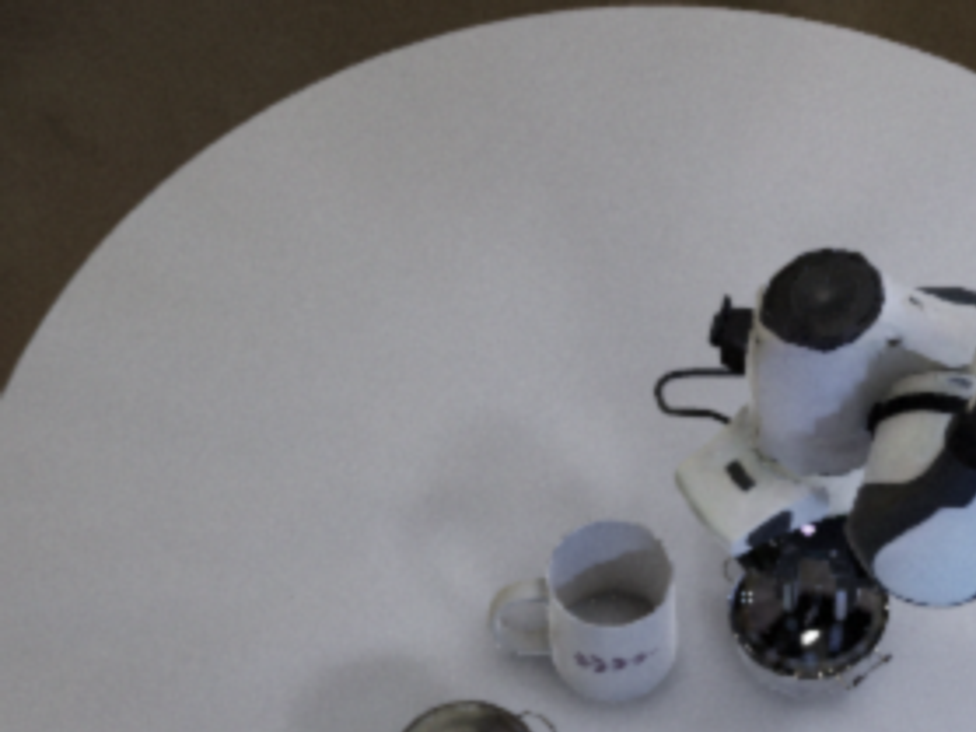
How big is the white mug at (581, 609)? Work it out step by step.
Physical span ≈ 12.0 cm
Edges: (487, 609), (675, 609)
Span in the image = 675 - 487 = 188 px
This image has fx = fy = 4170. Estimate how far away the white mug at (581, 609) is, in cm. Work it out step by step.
Depth = focal length * physical span / span in the image = 4170 * 12.0 / 188 = 266.2 cm
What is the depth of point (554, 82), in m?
2.919
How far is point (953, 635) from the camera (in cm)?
272.3
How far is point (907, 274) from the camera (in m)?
2.854
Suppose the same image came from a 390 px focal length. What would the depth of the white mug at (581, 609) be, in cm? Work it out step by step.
Depth = focal length * physical span / span in the image = 390 * 12.0 / 188 = 24.9 cm
